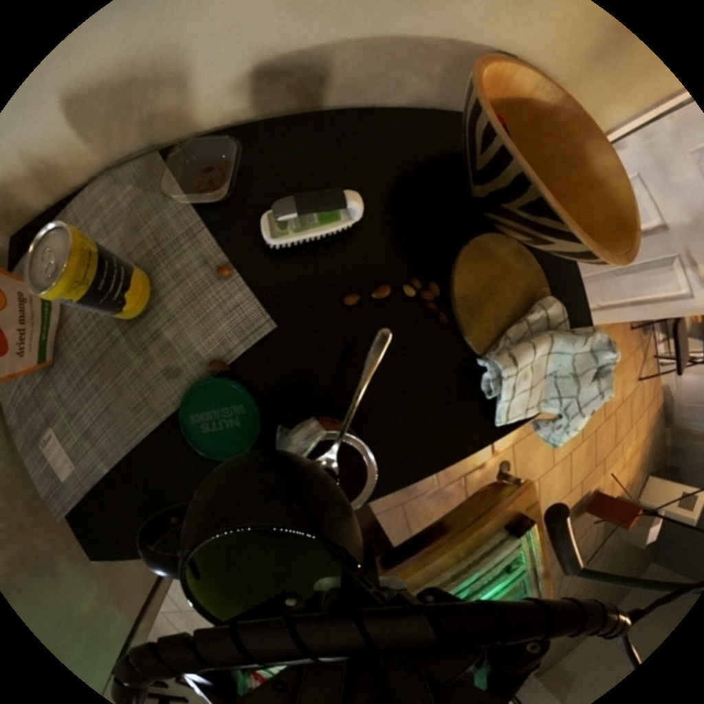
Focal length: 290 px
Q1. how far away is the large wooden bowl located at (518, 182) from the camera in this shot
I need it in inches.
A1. Around 8.1 inches.

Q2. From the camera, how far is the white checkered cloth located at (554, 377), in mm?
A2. Around 338 millimeters.

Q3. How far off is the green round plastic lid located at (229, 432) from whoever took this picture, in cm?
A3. Around 27.3 centimeters.

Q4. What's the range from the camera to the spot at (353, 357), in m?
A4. Around 0.308 meters.

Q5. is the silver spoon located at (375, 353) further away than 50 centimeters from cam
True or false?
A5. False.

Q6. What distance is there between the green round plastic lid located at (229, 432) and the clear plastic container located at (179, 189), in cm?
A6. Around 28.2 centimeters.

